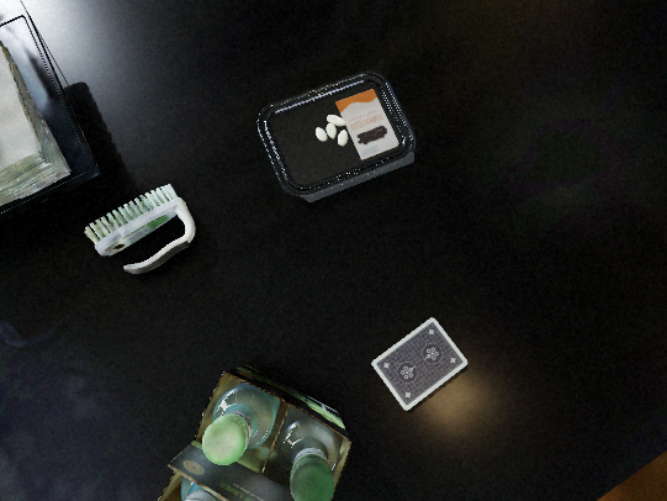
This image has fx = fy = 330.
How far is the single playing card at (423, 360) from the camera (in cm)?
36.8
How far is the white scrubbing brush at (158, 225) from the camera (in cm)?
36.2
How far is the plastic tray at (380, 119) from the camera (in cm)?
41.2
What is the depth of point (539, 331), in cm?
37.0
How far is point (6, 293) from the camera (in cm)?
37.0
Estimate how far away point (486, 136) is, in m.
0.407
